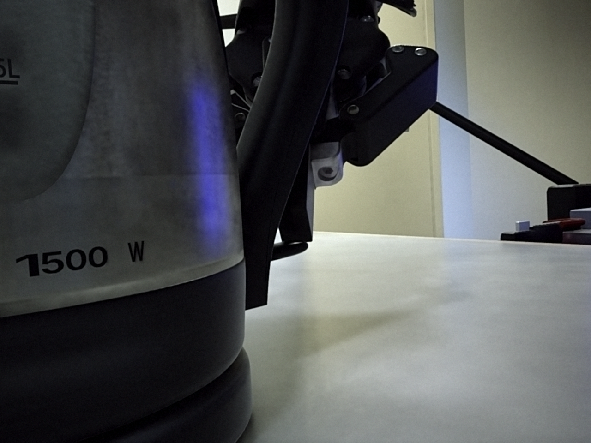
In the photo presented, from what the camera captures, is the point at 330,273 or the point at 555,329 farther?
the point at 330,273

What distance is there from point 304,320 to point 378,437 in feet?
0.47

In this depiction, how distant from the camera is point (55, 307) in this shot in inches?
4.37

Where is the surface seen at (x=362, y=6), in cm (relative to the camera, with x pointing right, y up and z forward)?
(3.4, 10.9, 31.0)

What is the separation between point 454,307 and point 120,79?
9.08 inches

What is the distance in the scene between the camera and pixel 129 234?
0.12 meters

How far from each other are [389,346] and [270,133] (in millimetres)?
97

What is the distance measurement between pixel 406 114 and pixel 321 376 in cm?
12.7

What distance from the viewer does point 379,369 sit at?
21.5cm

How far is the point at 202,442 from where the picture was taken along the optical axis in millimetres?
139

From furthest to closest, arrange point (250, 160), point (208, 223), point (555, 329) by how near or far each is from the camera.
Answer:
point (555, 329)
point (250, 160)
point (208, 223)

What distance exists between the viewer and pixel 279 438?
161 millimetres

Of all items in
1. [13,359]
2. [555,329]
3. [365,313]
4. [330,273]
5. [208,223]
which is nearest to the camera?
[13,359]

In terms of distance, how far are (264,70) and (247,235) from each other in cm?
6.8

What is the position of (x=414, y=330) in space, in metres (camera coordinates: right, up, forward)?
(0.052, -0.047, 0.266)

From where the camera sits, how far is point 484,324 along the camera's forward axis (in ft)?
0.89

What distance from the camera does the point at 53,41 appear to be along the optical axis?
0.11 m

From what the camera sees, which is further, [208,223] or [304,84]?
[304,84]

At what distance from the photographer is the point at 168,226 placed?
0.13 m

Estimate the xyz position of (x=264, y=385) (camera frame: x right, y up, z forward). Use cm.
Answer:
(-1.0, -5.5, 20.4)

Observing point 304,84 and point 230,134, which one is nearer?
point 230,134

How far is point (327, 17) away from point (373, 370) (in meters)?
0.13

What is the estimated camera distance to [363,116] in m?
0.25
